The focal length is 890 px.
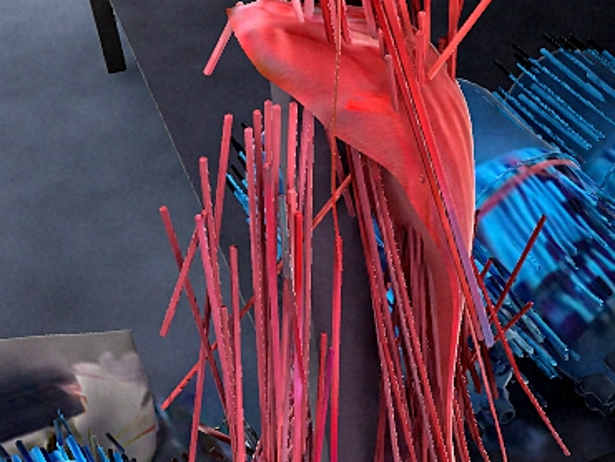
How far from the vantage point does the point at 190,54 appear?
1.19 meters

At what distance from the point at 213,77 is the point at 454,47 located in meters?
0.87

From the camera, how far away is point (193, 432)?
39.5cm

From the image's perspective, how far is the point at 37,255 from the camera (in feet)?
3.61

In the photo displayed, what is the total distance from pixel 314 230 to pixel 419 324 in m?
0.06

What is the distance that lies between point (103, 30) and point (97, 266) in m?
0.47

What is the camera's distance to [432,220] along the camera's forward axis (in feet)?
0.99

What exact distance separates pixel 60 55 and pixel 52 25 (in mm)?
117

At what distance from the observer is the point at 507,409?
2.012 feet

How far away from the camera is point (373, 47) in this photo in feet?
0.95

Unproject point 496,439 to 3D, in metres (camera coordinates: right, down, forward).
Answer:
(0.145, 0.160, 0.671)

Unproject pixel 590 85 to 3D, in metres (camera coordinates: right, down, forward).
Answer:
(0.244, -0.125, 0.760)

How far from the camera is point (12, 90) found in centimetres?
141.9

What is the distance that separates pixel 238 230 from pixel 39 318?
10.80 inches

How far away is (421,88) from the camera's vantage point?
0.949 ft

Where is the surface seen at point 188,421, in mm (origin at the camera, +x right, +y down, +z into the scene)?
(-116, 187, 880)

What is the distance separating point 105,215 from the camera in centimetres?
115.3
